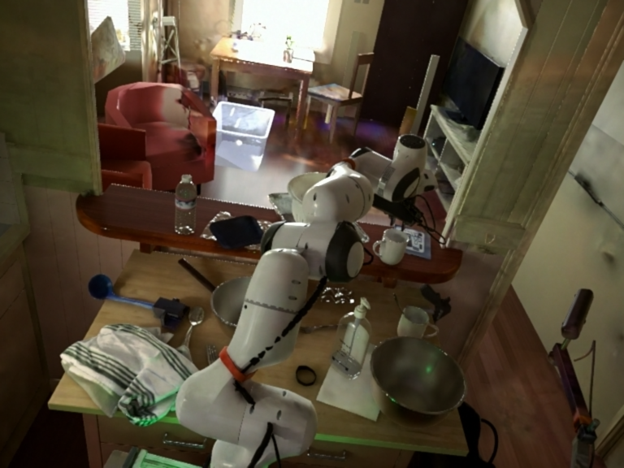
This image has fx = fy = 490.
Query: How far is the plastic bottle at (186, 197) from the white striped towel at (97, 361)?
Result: 52 centimeters
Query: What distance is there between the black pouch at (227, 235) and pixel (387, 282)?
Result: 55 centimeters
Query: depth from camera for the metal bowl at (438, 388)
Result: 137 centimeters
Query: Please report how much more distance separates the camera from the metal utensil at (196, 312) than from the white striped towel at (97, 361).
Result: 26 centimeters
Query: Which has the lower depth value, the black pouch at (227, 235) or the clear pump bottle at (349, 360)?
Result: the clear pump bottle
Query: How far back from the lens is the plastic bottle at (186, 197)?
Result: 148 centimeters
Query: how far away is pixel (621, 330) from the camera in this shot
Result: 242 centimeters
